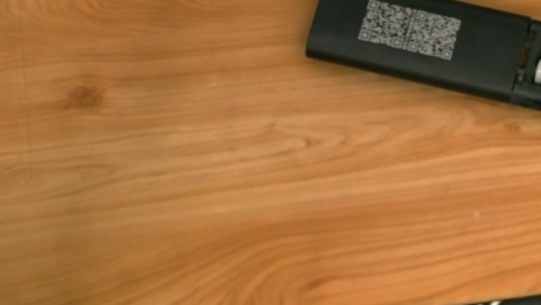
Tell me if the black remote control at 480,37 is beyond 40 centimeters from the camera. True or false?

true

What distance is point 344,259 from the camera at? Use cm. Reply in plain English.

Along the camera's viewing axis, point 344,259 is 84.0 centimeters out.

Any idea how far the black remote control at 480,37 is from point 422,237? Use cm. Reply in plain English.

The distance from the black remote control at 480,37 to point 422,237 is 8.9 centimeters.

